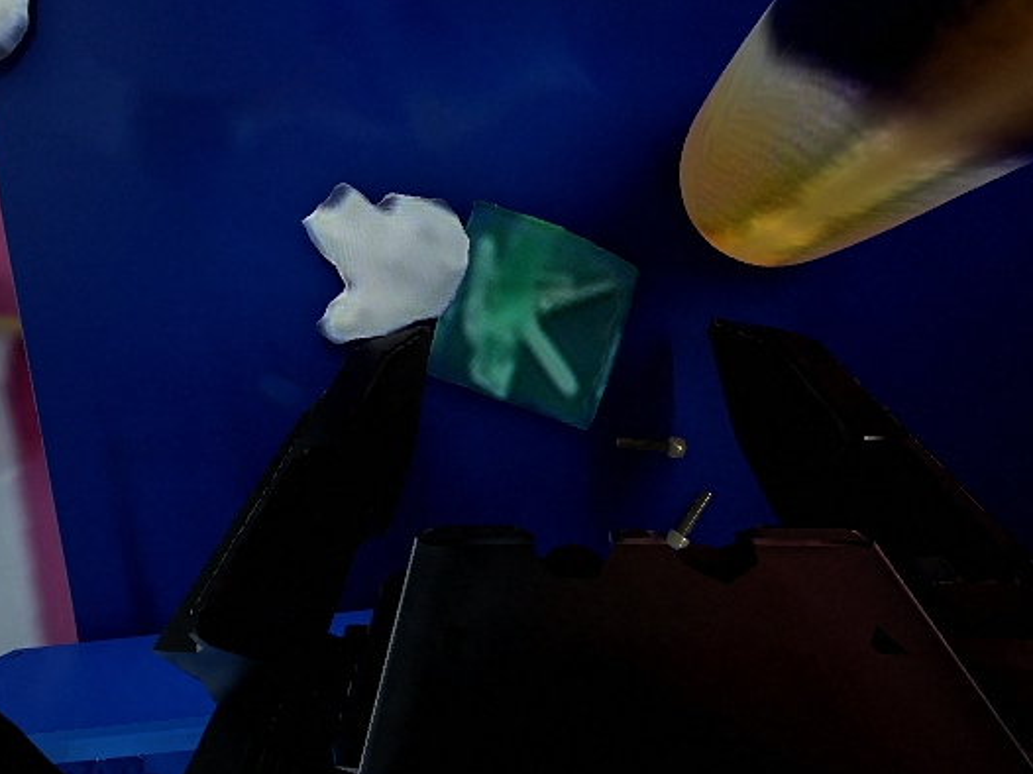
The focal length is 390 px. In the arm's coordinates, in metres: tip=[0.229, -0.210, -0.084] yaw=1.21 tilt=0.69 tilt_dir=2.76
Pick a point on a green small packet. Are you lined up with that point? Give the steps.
Green small packet: pixel (519, 338)
Going straight down, the gripper lands at: (560, 340)
Gap right in the picture ≈ -0.013 m
Gap up in the picture ≈ 0.000 m
Picture right, in the arm's axes = (cos(yaw), sin(yaw)) = (cos(1.21), sin(1.21)) = (0.353, 0.936)
Picture up, in the arm's axes = (-sin(yaw), cos(yaw)) = (-0.936, 0.353)
Move = gap right × picture right + gap up × picture up = -0.013 × (0.353, 0.936) + 0.000 × (-0.936, 0.353) = (-0.005, -0.012) m
New position = tip + move = (0.229, -0.210) + (-0.005, -0.012) = (0.224, -0.222) m
Length of the move = √((-0.005)² + (-0.012)²) = 0.013 m
Lined up (within 0.02 m)? 0.013 < 0.02, so yes
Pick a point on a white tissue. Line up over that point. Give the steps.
White tissue: pixel (401, 279)
Going straight down, the gripper lands at: (560, 340)
Gap right in the picture ≈ -0.047 m
Gap up in the picture ≈ 0.017 m
Picture right, in the arm's axes = (cos(yaw), sin(yaw)) = (cos(1.21), sin(1.21)) = (0.353, 0.936)
Picture up, in the arm's axes = (-sin(yaw), cos(yaw)) = (-0.936, 0.353)
Move = gap right × picture right + gap up × picture up = -0.047 × (0.353, 0.936) + 0.017 × (-0.936, 0.353) = (-0.033, -0.038) m
New position = tip + move = (0.229, -0.210) + (-0.033, -0.038) = (0.196, -0.248) m
Length of the move = √((-0.033)² + (-0.038)²) = 0.050 m
Lined up before moving (within 0.02 m)? 0.050 ≥ 0.02, so no
